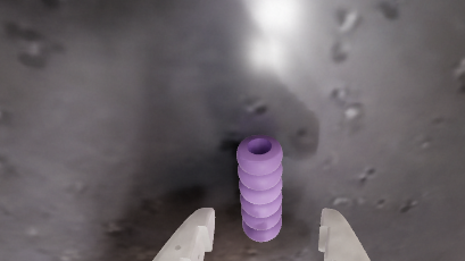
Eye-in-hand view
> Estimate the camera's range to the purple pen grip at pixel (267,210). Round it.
Somewhere near 11 cm.
